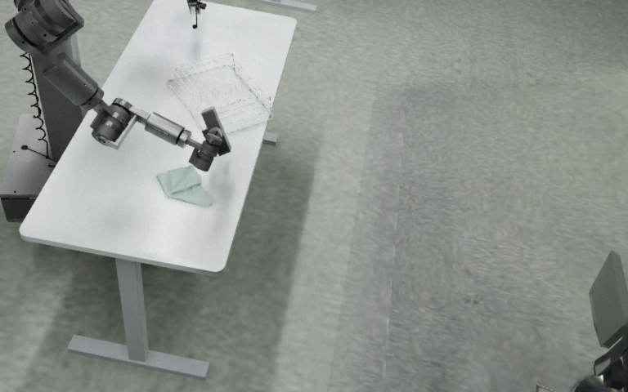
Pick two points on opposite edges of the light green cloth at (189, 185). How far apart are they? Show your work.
Actual size: about 13.9 cm
Edges: (170, 197), (201, 178)
Apparent size = sqrt((201 - 170)^2 + (197 - 178)^2) = 36 px
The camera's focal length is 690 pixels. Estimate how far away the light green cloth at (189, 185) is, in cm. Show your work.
Distance from the camera = focal length * actual size / apparent size = 690 * 13.9 / 36 = 266.4 cm
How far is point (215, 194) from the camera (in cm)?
252.7
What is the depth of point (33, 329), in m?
2.906
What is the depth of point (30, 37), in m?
1.993
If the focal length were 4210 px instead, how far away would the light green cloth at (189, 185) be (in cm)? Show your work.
Distance from the camera = focal length * actual size / apparent size = 4210 * 13.9 / 36 = 1625.5 cm
